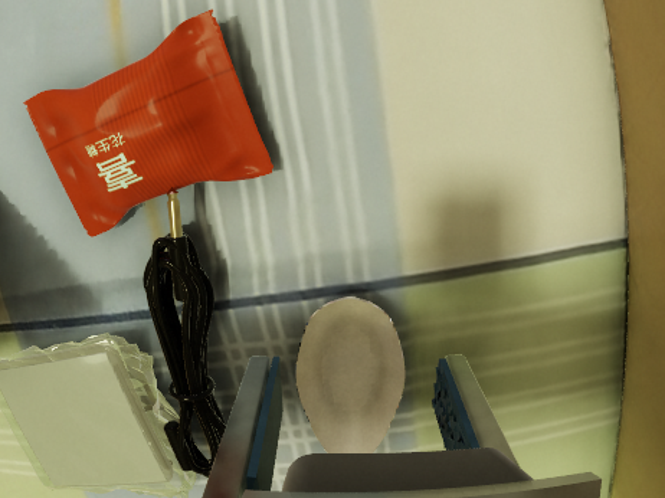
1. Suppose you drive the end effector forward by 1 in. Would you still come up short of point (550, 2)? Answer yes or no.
no
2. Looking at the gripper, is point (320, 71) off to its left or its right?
left
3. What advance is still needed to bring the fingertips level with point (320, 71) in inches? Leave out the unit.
0.6
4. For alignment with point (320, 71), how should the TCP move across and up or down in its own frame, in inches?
left: 0.4; up: 3.6
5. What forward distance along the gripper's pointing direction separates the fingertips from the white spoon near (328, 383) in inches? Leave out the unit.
0.5
